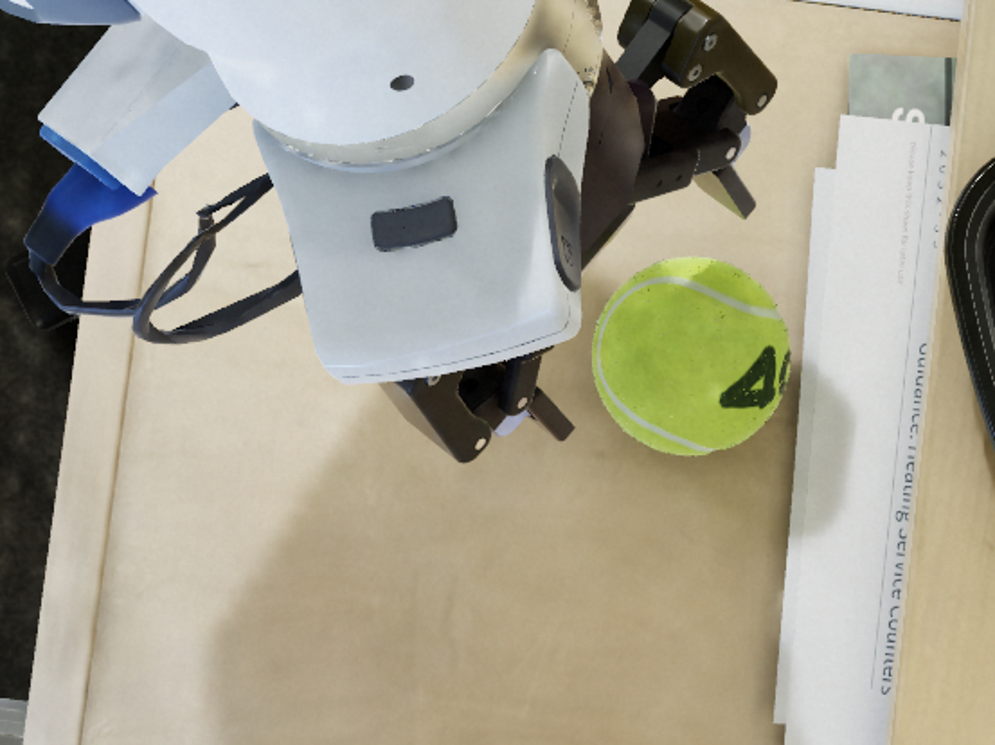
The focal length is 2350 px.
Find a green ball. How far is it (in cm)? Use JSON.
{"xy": [675, 364], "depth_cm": 76.4}
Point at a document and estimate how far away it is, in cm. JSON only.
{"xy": [887, 89], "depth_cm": 83.7}
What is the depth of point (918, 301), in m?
0.829
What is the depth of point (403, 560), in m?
0.819
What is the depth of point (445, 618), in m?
0.818
